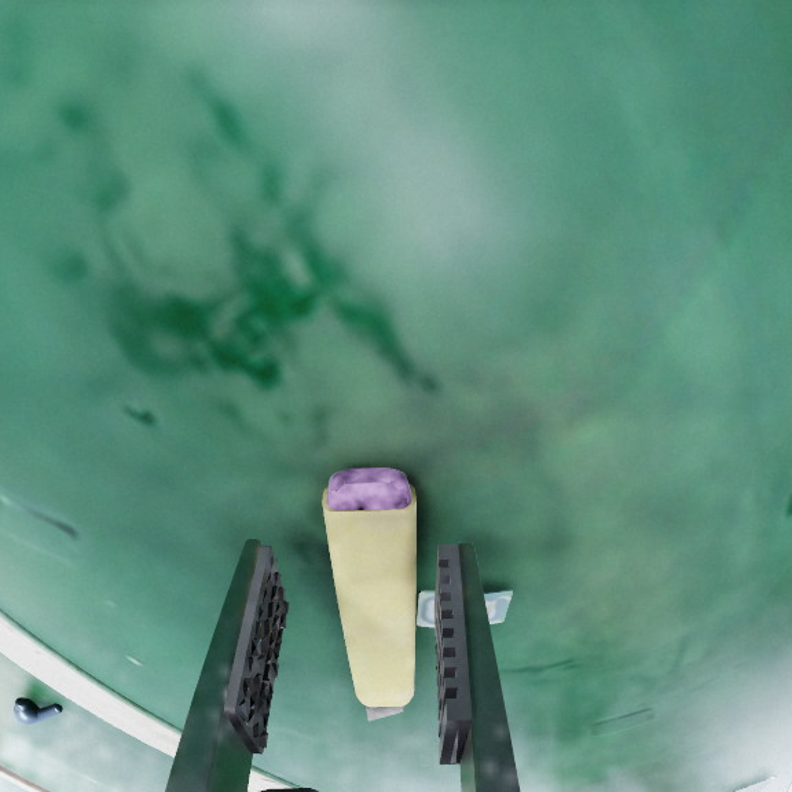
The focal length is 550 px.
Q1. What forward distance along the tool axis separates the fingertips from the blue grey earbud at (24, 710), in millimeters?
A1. 10 millimeters

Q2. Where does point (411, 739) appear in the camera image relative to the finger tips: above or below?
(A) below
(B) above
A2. (A) below

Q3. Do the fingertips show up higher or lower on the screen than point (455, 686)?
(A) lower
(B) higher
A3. (B) higher

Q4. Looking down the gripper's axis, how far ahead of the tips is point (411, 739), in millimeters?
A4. 13 millimeters

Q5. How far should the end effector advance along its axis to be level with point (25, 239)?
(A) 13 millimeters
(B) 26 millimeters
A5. (A) 13 millimeters

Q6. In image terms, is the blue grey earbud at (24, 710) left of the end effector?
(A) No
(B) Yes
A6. (B) Yes

